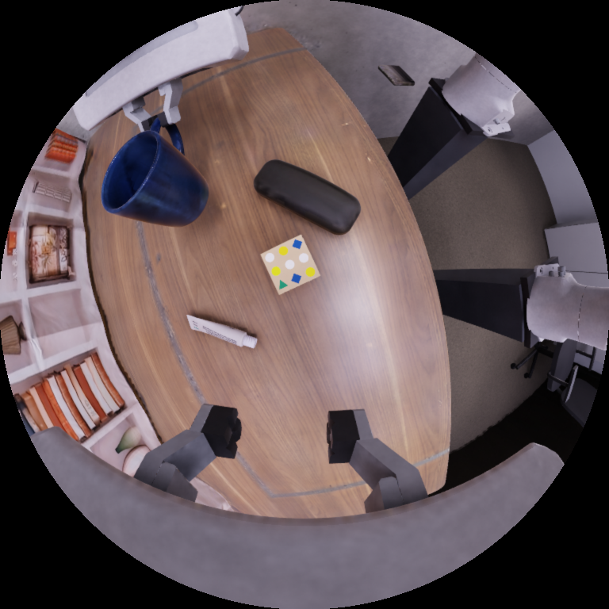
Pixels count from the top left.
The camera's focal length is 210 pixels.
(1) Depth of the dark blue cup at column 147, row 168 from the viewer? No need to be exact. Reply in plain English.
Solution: Along the camera's viewing axis, the dark blue cup at column 147, row 168 is 15cm out.
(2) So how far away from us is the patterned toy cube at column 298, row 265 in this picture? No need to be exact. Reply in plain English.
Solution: The z-distance from the camera to the patterned toy cube at column 298, row 265 is 25cm.
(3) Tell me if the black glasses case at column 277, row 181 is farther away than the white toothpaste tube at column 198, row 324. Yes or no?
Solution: No
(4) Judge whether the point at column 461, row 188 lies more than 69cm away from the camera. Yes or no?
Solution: Yes
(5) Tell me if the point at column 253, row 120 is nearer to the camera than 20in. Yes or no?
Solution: Yes
